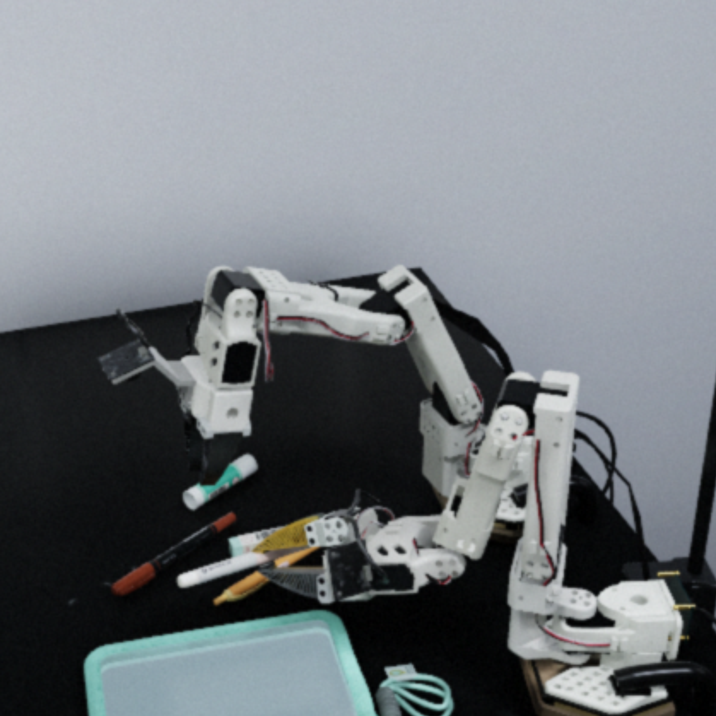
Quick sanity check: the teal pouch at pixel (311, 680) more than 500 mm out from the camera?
yep
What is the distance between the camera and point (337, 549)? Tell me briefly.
Close to 910 mm.
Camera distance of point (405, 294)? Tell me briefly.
Roughly 1029 mm from the viewpoint.
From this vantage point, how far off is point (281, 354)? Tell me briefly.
That's 1457 mm.
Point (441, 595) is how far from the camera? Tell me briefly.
Approximately 1101 mm.
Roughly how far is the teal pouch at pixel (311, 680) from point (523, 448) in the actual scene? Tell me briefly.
roughly 295 mm
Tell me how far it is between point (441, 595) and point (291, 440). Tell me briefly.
About 275 mm apart.
